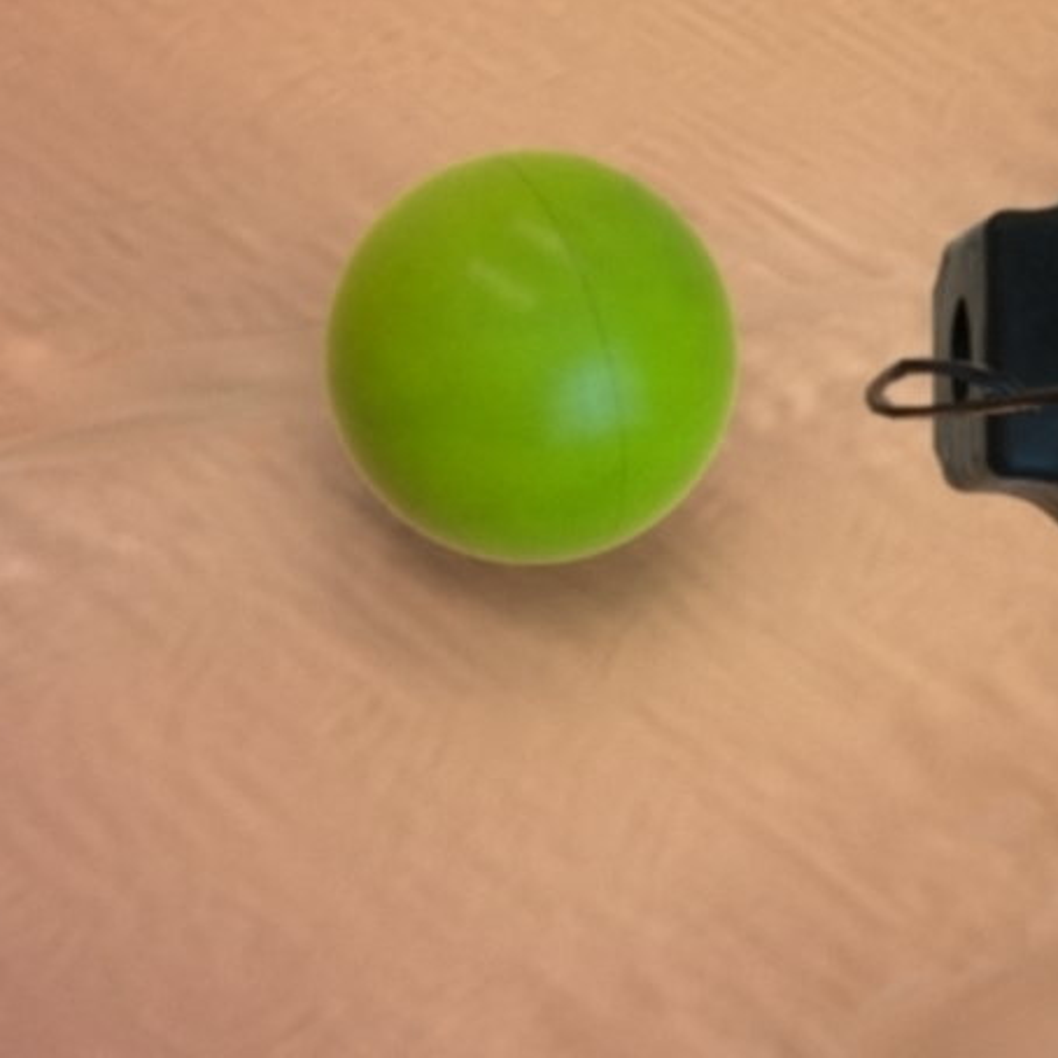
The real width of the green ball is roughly 6.1 cm.
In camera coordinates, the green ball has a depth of 60.3 cm.
